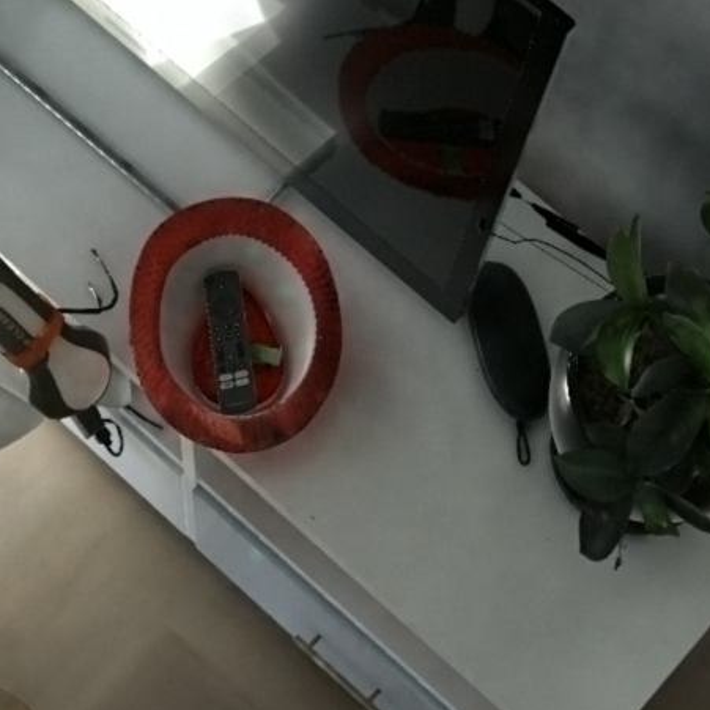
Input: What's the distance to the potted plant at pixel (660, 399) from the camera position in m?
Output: 1.47
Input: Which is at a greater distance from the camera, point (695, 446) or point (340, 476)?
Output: point (340, 476)
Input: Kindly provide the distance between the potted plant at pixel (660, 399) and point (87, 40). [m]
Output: 0.88
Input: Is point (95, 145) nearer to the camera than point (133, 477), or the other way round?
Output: point (95, 145)
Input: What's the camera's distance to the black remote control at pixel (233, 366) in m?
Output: 1.87
